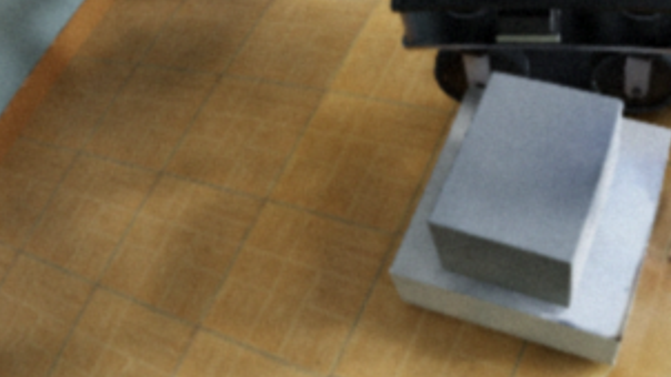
Q1. Ignore everything else; how wide is the grey box at (543, 198)? In mm, please. Return JSON.
A1. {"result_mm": 235}

Q2. Camera distance of the grey box at (543, 198)? In mm, please. Return JSON.
A2. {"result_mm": 911}

